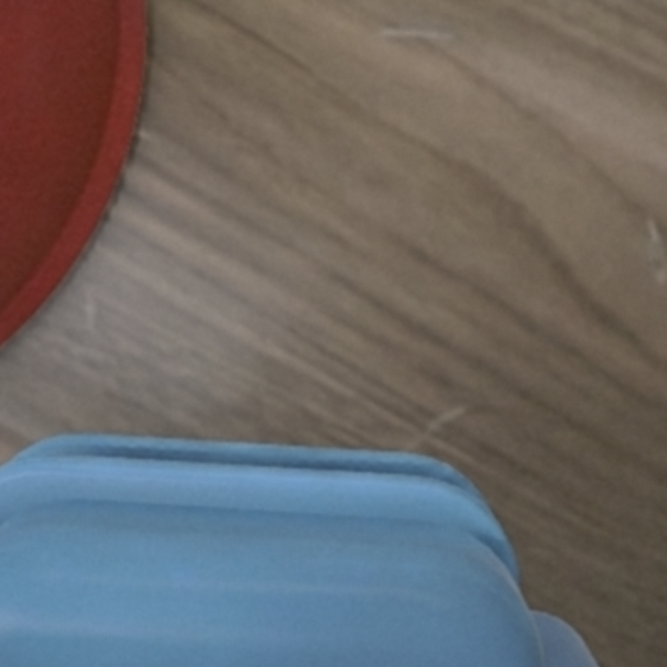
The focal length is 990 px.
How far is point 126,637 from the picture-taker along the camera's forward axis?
69mm

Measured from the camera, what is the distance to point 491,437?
19.6 centimetres

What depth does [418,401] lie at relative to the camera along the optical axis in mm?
195

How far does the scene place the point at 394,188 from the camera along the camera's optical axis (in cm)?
19.2

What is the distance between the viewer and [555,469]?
196 millimetres

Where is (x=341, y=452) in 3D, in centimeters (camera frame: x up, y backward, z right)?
(-1.1, -9.0, 0.1)

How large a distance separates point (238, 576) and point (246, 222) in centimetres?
12.9

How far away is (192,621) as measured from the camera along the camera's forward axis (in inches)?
2.72

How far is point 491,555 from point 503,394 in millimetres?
118

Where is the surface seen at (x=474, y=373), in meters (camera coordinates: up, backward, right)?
(-0.008, -0.195, 0.028)

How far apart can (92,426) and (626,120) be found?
0.120 m

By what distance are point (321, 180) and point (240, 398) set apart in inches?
1.79

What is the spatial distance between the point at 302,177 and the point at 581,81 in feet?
0.188

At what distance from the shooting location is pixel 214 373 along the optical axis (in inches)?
7.70

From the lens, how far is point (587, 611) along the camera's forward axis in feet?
0.651

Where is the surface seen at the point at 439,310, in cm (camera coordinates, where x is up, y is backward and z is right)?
(0.5, -19.4, 2.1)

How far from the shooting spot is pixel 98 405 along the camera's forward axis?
0.644ft

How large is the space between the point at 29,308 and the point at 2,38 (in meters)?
0.053
